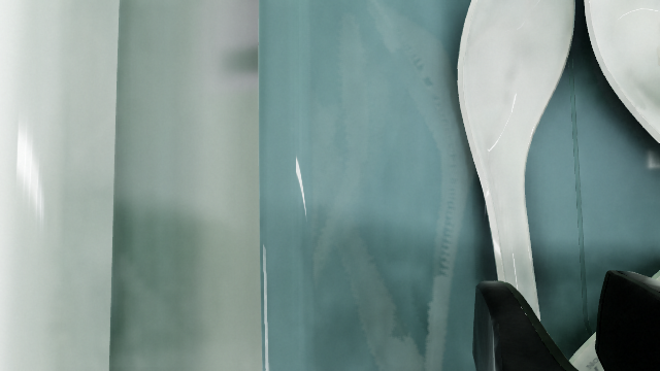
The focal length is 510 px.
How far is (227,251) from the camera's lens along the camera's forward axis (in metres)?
0.16

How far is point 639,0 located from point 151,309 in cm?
17.2

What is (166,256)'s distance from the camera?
0.13 m

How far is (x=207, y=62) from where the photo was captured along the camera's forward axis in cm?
15.1

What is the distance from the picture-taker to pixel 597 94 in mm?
169

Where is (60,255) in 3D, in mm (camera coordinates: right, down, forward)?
(-43, 11, 81)

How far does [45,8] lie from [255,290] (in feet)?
0.36

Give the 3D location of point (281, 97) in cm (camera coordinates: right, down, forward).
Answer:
(-1.2, -2.1, 12.1)

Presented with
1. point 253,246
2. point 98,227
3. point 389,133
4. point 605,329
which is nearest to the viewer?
point 98,227

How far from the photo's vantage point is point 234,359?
156 mm

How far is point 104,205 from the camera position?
0.09 m

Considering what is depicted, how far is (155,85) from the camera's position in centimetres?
13.1

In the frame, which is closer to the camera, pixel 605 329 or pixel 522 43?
pixel 605 329

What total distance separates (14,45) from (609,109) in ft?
0.55

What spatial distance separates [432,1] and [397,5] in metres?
0.02

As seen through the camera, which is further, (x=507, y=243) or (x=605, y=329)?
(x=507, y=243)

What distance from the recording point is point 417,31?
159mm
